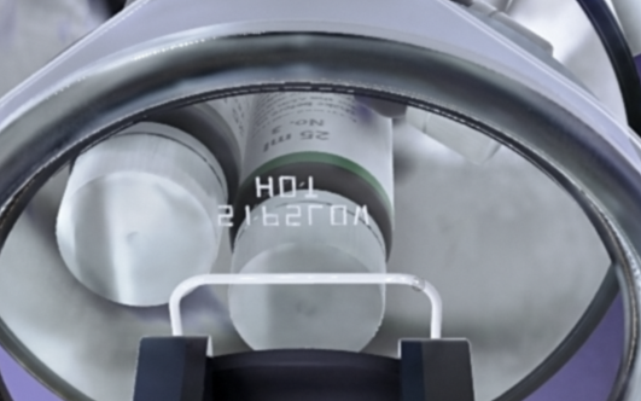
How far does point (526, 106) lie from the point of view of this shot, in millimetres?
118 millimetres.
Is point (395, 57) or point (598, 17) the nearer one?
Point (395, 57).
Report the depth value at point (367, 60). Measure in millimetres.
116 millimetres.
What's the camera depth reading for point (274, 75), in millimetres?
117 millimetres.
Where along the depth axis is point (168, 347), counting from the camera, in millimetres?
138 millimetres.
